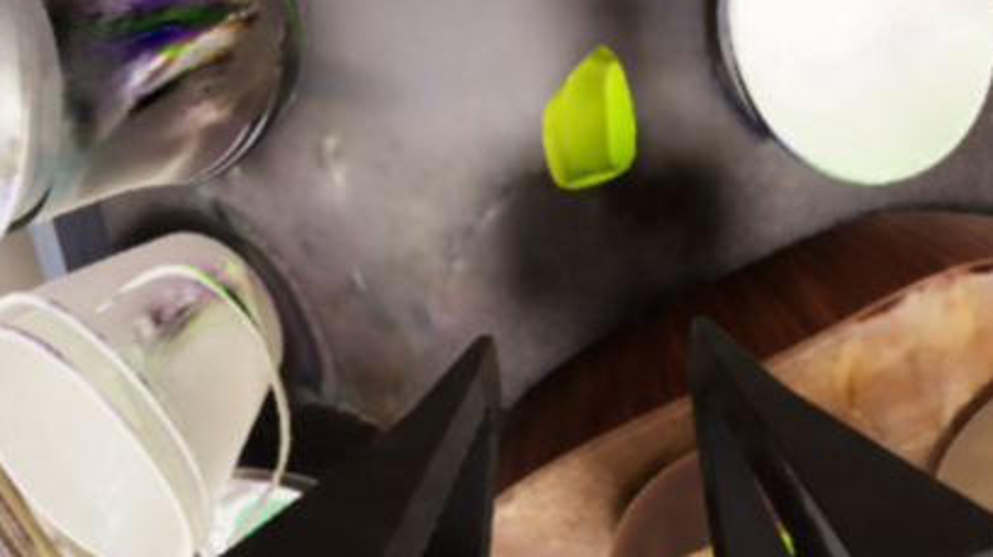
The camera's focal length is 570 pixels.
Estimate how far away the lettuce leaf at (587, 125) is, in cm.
23.6
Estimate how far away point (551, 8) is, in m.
0.217
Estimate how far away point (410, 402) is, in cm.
27.7
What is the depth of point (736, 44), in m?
0.163
